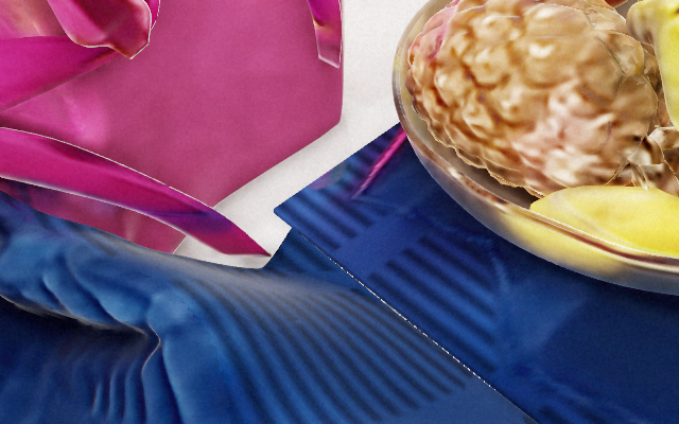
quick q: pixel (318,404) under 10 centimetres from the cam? no
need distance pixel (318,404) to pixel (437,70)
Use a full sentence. The actual distance between pixel (318,404) and pixel (437,70) is close to 16.0 centimetres.
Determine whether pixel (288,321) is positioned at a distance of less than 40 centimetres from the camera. yes
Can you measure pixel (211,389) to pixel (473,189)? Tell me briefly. Straight-line distance, pixel (211,389) to pixel (473,189): 13.8 centimetres.
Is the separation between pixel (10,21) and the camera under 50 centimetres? yes
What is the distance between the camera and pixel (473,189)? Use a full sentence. The camera is separated from pixel (473,189) by 30.0 centimetres.
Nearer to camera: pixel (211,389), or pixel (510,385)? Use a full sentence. In this photo, of pixel (211,389) and pixel (510,385), the one closer to the camera is pixel (211,389).
